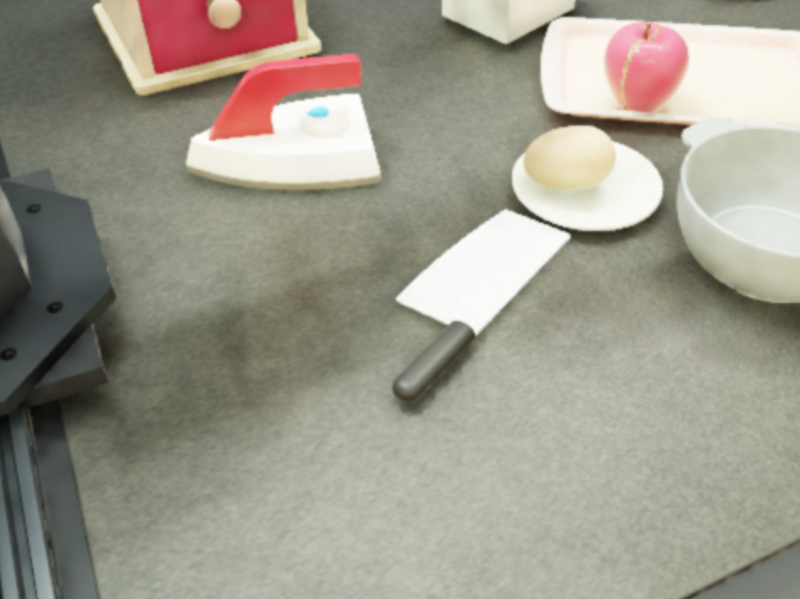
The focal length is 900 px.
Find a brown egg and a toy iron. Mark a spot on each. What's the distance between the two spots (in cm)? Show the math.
Brown egg: pixel (556, 149), depth ≈ 57.3 cm
Toy iron: pixel (313, 141), depth ≈ 59.8 cm
Difference in the image plane ≈ 15.9 cm
Depth difference = 59.8 - 57.3 = 2.5 cm
Total distance = √(difference in the image plane² + depth difference²) = √(15.9² + 2.5²) = 16.1 cm
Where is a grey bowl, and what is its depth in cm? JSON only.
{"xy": [792, 209], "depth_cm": 58.1}
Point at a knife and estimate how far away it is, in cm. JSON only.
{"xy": [462, 295], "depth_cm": 52.2}
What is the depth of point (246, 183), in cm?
59.9
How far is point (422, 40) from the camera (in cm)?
75.2
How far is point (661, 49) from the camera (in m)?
0.627
